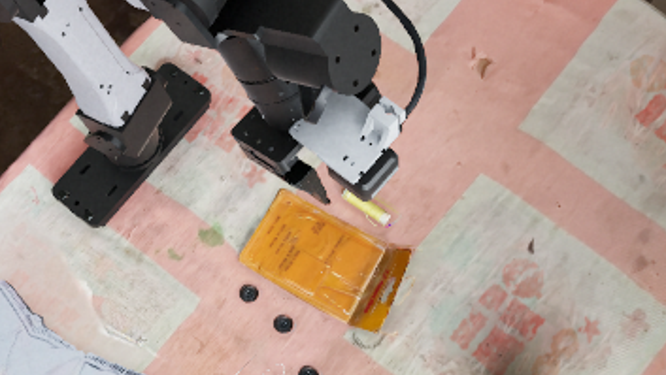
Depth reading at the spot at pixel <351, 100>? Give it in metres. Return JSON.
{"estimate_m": 0.92}
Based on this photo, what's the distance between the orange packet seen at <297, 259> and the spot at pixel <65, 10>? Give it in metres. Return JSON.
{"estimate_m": 0.39}
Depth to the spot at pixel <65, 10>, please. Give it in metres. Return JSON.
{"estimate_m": 1.06}
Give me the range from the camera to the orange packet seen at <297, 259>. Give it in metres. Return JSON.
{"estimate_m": 1.31}
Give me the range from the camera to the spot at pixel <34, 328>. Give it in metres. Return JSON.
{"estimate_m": 1.30}
